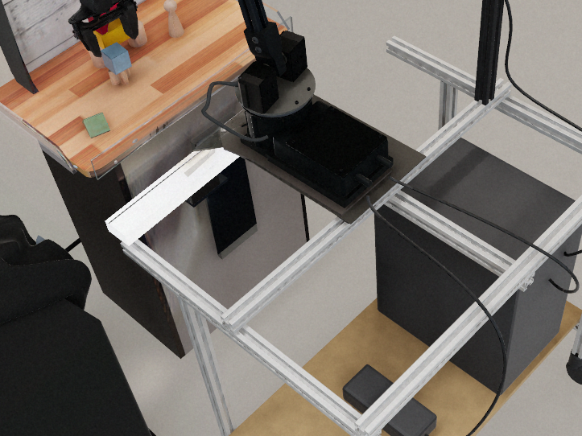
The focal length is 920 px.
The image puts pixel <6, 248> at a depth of 1.18 m.
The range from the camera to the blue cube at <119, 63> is 1.34 m.
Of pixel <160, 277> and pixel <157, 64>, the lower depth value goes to pixel <160, 277>.
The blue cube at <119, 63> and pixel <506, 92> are 0.56 m apart.
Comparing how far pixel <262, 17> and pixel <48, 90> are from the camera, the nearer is pixel <262, 17>.
